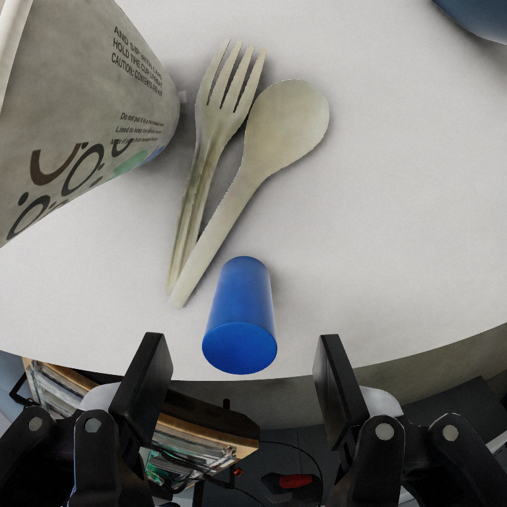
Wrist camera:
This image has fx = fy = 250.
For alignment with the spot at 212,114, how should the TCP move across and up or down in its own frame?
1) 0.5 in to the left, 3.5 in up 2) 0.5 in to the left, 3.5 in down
1
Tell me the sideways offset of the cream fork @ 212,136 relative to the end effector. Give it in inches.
0.6 in to the left
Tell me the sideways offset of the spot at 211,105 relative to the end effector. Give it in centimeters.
1.4 cm to the left
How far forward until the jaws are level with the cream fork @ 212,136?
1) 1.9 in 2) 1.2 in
1
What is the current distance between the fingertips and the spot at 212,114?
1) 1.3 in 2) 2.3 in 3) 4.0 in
3
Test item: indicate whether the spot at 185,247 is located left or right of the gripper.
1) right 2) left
2
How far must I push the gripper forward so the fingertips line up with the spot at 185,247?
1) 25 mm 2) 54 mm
2
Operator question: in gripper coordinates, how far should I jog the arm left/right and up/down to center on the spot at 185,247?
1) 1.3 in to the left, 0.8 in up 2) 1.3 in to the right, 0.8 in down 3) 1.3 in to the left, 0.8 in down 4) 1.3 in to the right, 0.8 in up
1
